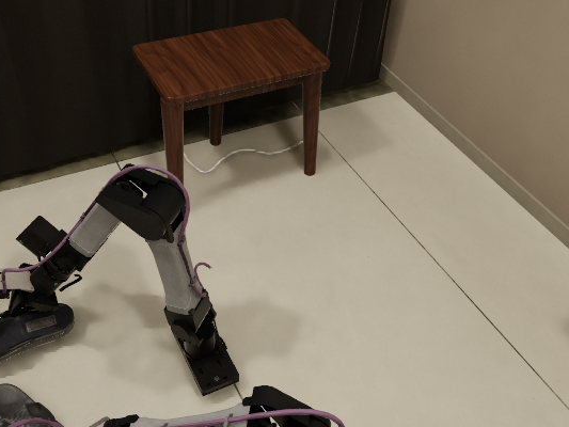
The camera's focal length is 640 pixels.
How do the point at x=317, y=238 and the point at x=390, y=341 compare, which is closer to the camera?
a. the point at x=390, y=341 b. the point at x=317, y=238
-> a
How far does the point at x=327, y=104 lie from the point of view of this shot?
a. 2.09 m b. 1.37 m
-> a
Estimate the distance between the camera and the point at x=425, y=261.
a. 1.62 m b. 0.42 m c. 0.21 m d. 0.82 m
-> a
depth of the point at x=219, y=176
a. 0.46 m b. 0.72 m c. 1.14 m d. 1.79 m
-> d
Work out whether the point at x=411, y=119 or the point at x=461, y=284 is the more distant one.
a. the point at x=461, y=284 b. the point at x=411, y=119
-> b
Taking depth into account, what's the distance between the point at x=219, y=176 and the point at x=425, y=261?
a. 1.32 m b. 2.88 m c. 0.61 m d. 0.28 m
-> c
